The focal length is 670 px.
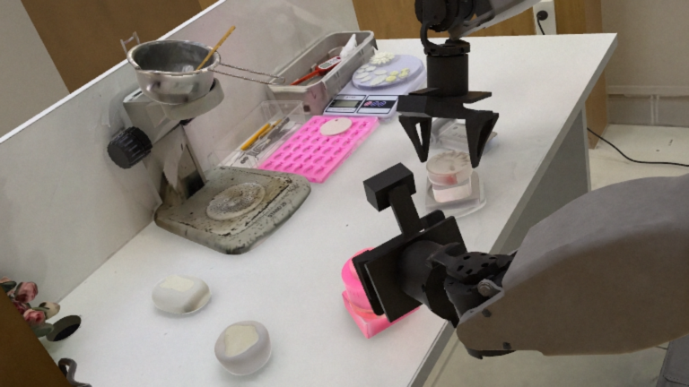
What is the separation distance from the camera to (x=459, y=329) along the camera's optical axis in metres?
0.51

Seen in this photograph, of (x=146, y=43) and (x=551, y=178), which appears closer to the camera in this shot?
(x=146, y=43)

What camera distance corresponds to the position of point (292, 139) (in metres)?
1.28

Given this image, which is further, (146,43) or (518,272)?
(146,43)

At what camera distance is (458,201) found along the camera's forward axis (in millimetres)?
962

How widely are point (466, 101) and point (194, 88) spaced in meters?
0.39

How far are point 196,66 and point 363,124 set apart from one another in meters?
0.34

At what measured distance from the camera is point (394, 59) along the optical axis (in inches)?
55.51

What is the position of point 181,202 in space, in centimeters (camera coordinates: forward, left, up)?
(116.4, 28.1, -1.6)

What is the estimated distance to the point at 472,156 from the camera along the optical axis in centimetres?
92.8

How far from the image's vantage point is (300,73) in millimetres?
1468

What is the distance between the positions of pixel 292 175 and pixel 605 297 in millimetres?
756

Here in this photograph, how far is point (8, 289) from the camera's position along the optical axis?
35.71 inches

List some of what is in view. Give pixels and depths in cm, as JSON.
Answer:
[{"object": "grey microscope stand", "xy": [227, 195], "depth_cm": 114.3}, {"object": "translucent square mold", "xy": [450, 193], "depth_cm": 96.1}, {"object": "metal pot", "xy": [168, 69], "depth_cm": 105.1}, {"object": "pink fish mold tray", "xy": [306, 145], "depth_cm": 124.5}, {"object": "lavender kitchen scale", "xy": [360, 106], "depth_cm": 130.7}]

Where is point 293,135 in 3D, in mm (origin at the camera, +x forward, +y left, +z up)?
(1292, 97, 111)

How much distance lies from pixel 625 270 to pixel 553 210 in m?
1.20

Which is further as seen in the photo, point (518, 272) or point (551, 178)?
point (551, 178)

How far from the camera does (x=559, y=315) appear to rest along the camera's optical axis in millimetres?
466
